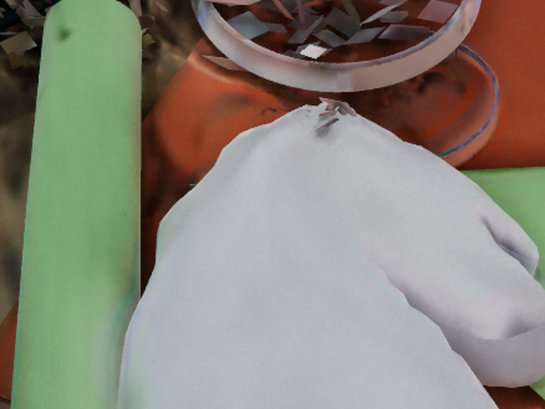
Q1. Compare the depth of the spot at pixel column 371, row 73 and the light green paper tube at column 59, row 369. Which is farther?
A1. The spot at pixel column 371, row 73.

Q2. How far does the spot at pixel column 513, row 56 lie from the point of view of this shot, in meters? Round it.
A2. 0.27 meters.

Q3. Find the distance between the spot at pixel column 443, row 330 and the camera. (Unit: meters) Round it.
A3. 0.20 meters.

